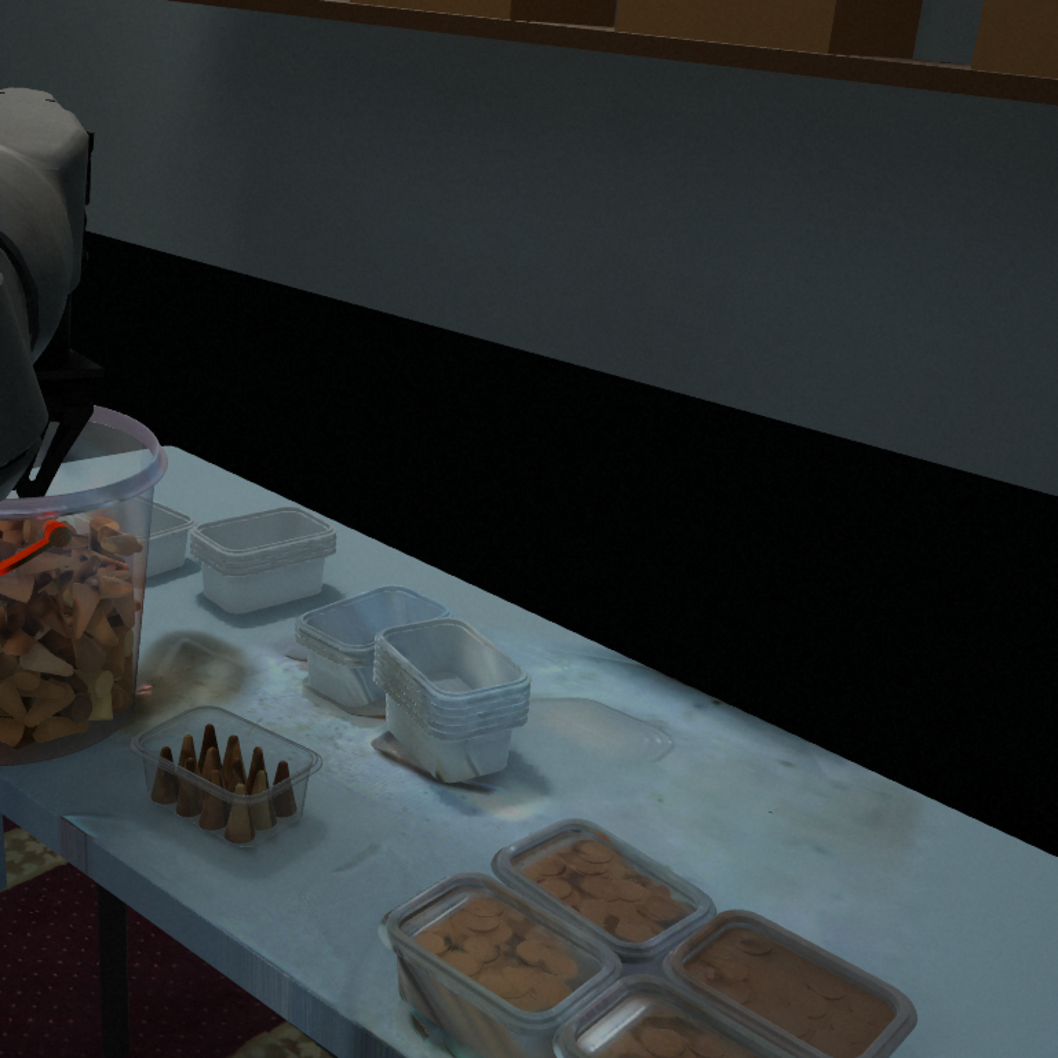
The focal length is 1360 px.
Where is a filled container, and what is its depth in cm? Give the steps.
Location: (460, 977)
Edges: (445, 1029), (534, 902)
Span in pixels = sqrt((534 - 445)**2 + (1029 - 902)**2) = 155 px
Actual span ~ 7.9 cm
Depth = focal length * actual span / span in pixels = 1360 * 7.9 / 155 = 69.3 cm
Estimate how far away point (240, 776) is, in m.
0.85
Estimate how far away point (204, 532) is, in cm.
114.3
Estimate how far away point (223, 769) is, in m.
0.88
